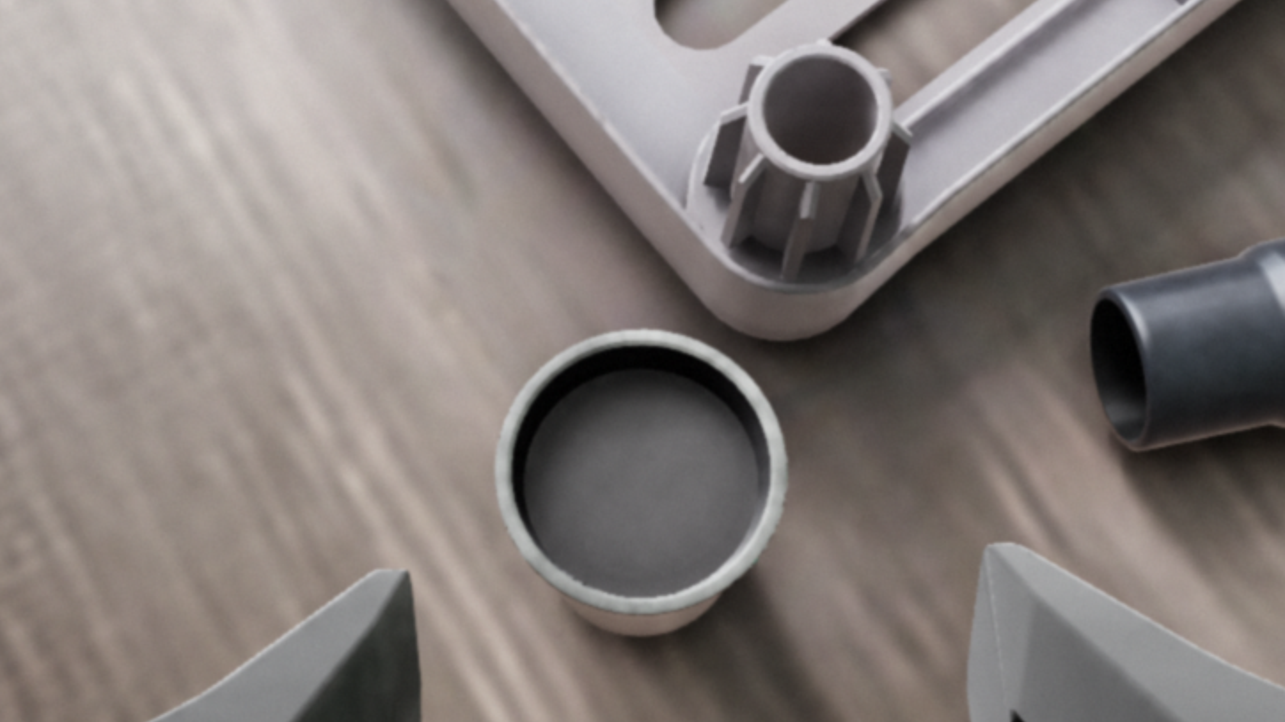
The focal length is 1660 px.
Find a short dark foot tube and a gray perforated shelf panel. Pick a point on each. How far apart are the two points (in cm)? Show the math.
Short dark foot tube: pixel (623, 533), depth ≈ 16.2 cm
Gray perforated shelf panel: pixel (778, 187), depth ≈ 16.6 cm
Difference across the image ≈ 3.8 cm
Depth difference = 16.6 − 16.2 = 0.4 cm
Distance = √(difference across the image² + depth difference²) = √(3.8² + 0.4²) = 3.8 cm
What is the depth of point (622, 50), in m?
0.205
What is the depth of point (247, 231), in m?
0.203
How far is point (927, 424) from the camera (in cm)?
19.9
